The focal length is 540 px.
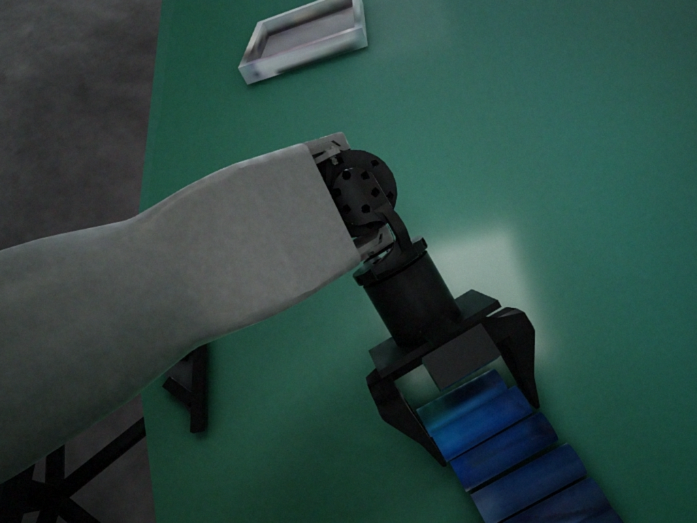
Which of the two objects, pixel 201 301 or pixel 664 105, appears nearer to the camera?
pixel 201 301

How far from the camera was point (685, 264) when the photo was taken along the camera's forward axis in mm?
472

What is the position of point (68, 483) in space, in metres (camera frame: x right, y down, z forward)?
(-0.635, 0.502, 1.229)

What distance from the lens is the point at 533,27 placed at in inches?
26.45

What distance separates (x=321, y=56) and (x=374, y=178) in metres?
0.44

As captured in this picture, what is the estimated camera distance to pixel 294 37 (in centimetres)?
79.1

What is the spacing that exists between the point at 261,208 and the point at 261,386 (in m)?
0.26

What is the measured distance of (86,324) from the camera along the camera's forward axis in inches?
9.93

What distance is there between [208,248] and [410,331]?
0.17 metres

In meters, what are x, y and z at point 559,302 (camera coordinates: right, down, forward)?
(0.190, 0.037, 0.486)

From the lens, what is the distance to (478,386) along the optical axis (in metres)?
0.44

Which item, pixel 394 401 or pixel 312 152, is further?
pixel 394 401

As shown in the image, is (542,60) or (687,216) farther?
(542,60)

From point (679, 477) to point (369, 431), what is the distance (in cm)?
23.7

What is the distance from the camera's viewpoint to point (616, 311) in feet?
1.54

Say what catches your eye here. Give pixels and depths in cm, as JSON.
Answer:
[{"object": "shallow rectangular tray", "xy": [310, 33], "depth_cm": 78.6}, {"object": "blue battery pack", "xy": [487, 397], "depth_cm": 44.0}]

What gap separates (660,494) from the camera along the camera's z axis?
0.39 metres

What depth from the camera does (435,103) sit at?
0.65 meters
